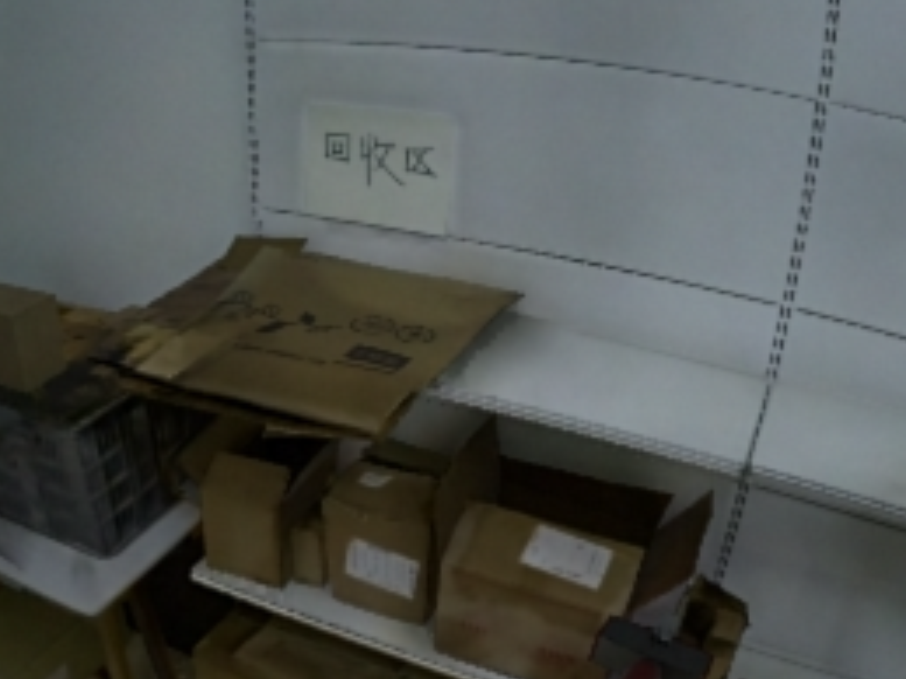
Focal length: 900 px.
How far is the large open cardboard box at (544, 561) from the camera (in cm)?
134.2
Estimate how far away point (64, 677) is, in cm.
223.8
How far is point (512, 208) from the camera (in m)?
1.307
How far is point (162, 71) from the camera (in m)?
1.526
